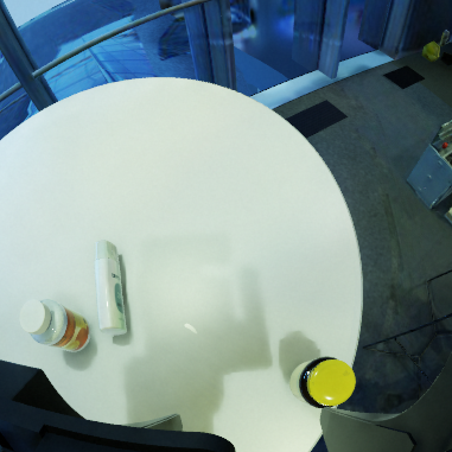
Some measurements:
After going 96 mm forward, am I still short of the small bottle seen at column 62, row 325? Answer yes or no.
Yes
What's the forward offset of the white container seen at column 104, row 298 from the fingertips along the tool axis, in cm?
18.8 cm more.
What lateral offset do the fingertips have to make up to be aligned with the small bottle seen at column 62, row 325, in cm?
My estimate is 20.5 cm left.
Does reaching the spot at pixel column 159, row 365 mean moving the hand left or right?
Left, I think.
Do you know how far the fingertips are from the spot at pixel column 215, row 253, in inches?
10.7 in.
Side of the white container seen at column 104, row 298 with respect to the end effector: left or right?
It's left for the white container seen at column 104, row 298.
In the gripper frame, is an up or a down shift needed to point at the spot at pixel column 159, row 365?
It's down in the gripper's frame.
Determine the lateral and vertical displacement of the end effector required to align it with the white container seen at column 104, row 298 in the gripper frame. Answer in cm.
Go 16.7 cm left and 3.1 cm down.
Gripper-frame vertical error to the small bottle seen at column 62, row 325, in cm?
The gripper should go 4.7 cm down.
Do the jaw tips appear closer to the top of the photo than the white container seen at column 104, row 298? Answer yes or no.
No.
